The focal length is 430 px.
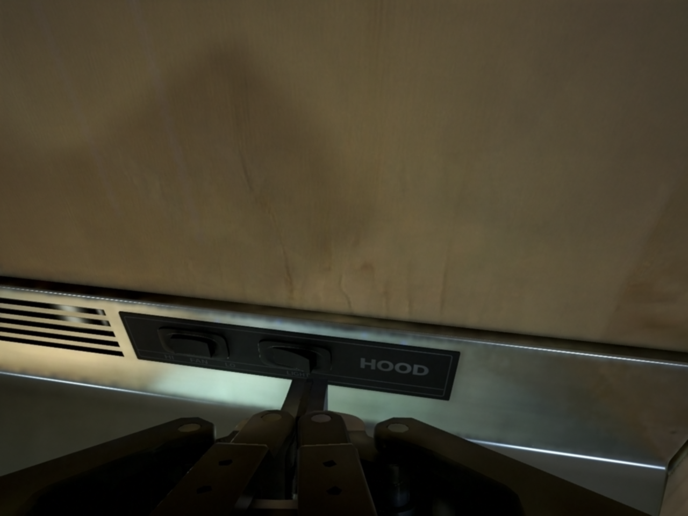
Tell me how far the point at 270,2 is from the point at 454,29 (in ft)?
0.157

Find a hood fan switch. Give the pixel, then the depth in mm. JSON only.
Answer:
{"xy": [187, 343], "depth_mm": 186}

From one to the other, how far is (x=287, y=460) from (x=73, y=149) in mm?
125

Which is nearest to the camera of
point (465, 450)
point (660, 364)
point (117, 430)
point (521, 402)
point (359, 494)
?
point (359, 494)

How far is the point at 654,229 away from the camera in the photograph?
130 millimetres

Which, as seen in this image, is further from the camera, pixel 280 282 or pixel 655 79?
pixel 280 282

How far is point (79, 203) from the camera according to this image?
0.160 meters

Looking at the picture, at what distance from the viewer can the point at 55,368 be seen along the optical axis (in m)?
0.220

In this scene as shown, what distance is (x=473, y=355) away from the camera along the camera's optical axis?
16.7 centimetres

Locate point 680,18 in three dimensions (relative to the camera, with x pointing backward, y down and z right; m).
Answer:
(-0.100, -0.056, 0.078)

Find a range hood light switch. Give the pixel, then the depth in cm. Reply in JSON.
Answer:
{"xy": [297, 356], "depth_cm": 17.8}

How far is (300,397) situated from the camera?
131 mm

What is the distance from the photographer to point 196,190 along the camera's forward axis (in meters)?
0.149

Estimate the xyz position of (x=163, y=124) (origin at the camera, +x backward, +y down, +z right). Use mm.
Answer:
(-136, -42, -57)

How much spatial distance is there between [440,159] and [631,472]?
16.7cm

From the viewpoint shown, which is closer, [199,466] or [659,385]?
[199,466]

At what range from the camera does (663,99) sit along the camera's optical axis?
0.110 m

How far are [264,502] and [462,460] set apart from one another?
3.9cm

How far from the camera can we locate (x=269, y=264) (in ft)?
0.534
